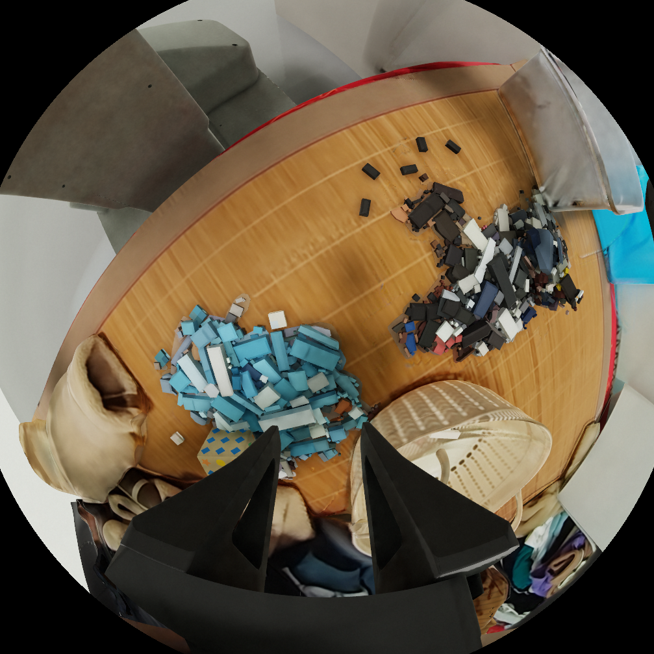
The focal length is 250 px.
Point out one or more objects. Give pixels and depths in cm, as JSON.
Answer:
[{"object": "plastic container", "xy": [556, 180], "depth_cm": 16.4}, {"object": "beige cloth", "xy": [100, 392], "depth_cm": 18.9}]

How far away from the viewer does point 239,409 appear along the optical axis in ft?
0.759

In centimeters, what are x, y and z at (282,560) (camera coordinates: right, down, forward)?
(-6.1, 32.1, 22.3)

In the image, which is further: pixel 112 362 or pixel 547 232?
pixel 112 362

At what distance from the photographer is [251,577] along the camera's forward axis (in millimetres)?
47

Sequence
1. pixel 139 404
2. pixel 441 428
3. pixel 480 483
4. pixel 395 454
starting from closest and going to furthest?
pixel 395 454 < pixel 441 428 < pixel 139 404 < pixel 480 483

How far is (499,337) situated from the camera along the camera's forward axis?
239 millimetres

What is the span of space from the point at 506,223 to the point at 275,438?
1.007 ft

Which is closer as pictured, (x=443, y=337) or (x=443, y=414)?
(x=443, y=414)

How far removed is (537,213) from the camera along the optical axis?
0.203 m

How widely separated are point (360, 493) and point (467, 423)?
0.597 ft

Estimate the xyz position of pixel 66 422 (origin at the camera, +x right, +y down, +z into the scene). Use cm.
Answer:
(-36.5, 13.3, 18.3)

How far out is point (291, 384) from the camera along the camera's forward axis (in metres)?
0.240

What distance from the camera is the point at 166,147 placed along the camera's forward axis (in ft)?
0.666

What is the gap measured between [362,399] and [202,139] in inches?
15.84

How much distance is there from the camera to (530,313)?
225mm

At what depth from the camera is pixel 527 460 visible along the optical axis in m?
0.199

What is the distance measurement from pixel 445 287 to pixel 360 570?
0.394 metres
